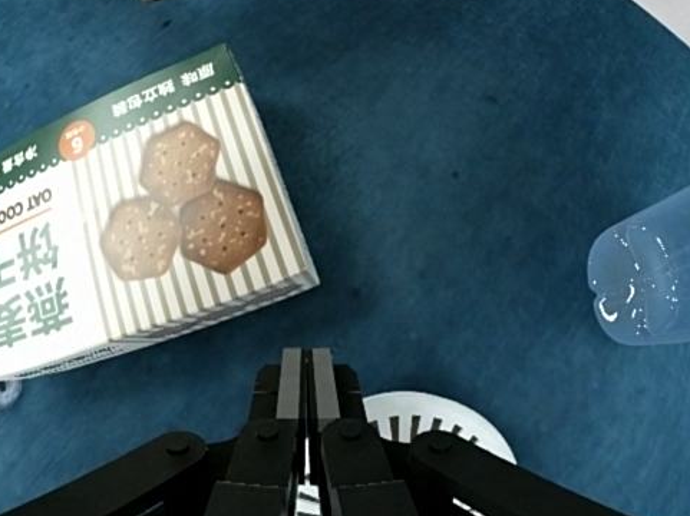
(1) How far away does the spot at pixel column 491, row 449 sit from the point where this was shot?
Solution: 6.3 in
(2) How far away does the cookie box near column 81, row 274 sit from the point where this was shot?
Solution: 6.2 in
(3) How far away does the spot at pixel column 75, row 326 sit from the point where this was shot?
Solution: 6.1 in
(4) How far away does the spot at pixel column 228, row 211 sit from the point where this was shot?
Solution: 6.3 in
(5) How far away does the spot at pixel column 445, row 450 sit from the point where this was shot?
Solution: 3.5 in
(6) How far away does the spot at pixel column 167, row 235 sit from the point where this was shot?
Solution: 6.3 in
